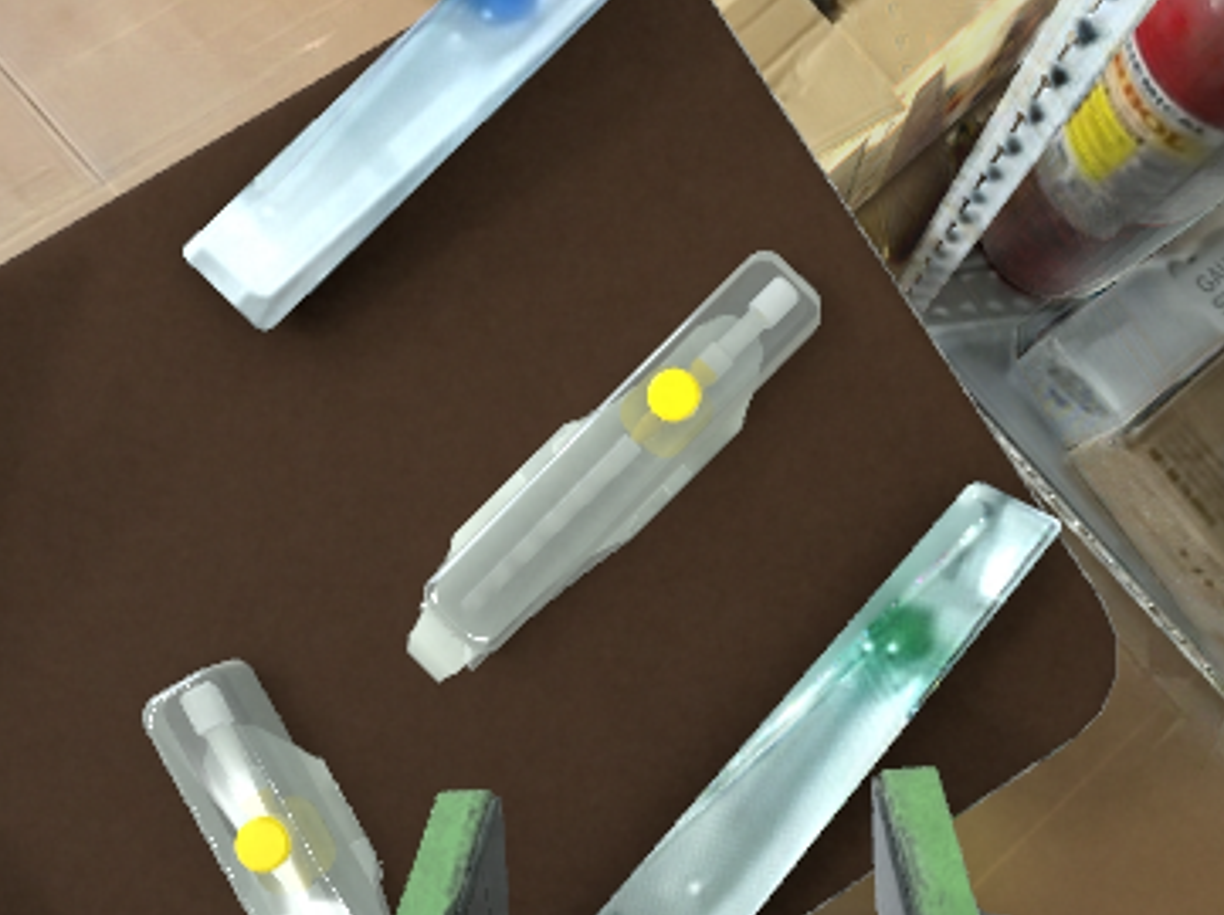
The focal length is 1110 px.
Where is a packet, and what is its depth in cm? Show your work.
Pixel: (893, 638)
Endpoints: (773, 713), (857, 786)
Size in the image = √((857 - 773)² + (786 - 713)²) = 111 px
True size ≈ 2.4 cm
Depth = focal length · true size / size in the image = 1110 · 2.4 / 111 = 24.0 cm
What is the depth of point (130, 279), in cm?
27.0
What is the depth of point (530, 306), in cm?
27.2
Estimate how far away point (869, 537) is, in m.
0.270
